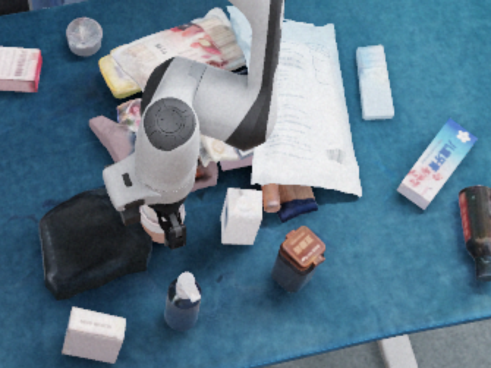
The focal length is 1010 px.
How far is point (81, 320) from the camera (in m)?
1.50
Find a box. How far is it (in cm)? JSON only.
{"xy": [94, 339], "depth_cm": 150.4}
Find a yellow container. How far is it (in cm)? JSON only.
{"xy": [119, 81], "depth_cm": 170.3}
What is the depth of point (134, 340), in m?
1.58
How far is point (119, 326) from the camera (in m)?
1.50
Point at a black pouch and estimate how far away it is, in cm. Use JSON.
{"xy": [94, 247], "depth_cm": 158.4}
